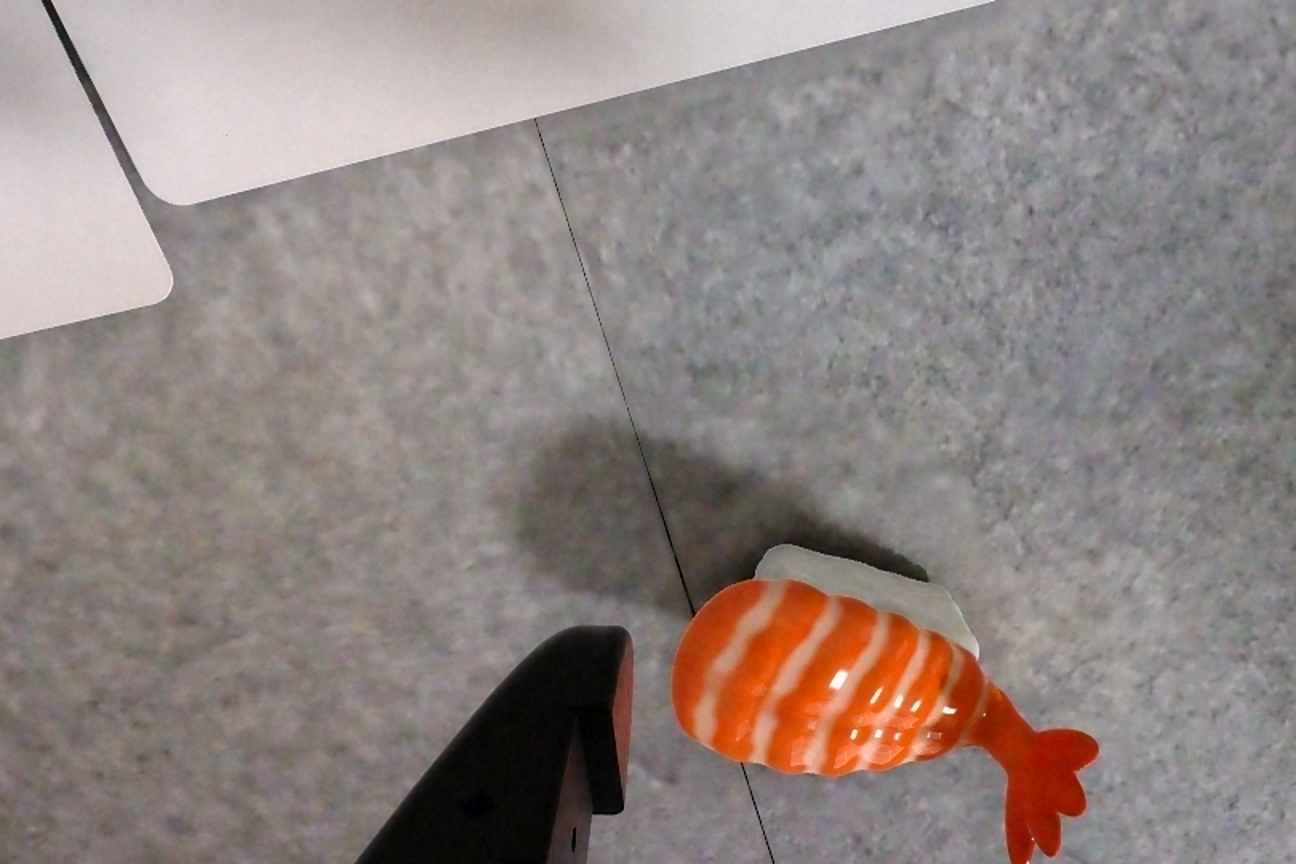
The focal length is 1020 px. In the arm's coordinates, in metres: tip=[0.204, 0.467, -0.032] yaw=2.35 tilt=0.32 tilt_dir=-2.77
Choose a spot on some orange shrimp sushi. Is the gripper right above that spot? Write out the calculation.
Orange shrimp sushi: pixel (813, 628)
Going straight down, the gripper lands at: (765, 383)
Gap right in the image ~ 0.002 m
Gap up in the image ~ -0.018 m
Image right, in the arm's axes = (cos(yaw), sin(yaw)) = (cos(2.35), sin(2.35)) = (-0.703, 0.711)
Image up, in the arm's axes = (-sin(yaw), cos(yaw)) = (-0.711, -0.703)
Move = gap right * image right + gap up * image up = 0.002 * (-0.703, 0.711) + (-0.018) * (-0.711, -0.703) = (0.011, 0.014) m
Target = tip + move = (0.204, 0.467) + (0.011, 0.014) = (0.215, 0.481) m
Distance to move = sqrt(0.011**2 + 0.014**2) = 0.018 m
Lined up (within 0.02 m)? 0.018 < 0.02, so yes
